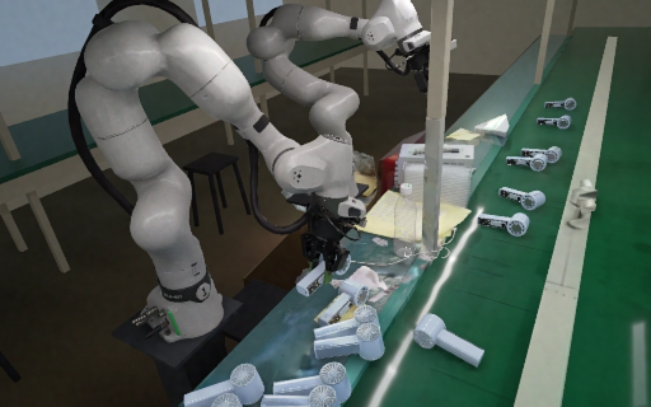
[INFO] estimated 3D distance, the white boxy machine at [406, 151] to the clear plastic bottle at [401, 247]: 48.5 cm
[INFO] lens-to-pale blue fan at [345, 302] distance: 108.7 cm
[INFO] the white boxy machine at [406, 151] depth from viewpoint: 162.5 cm
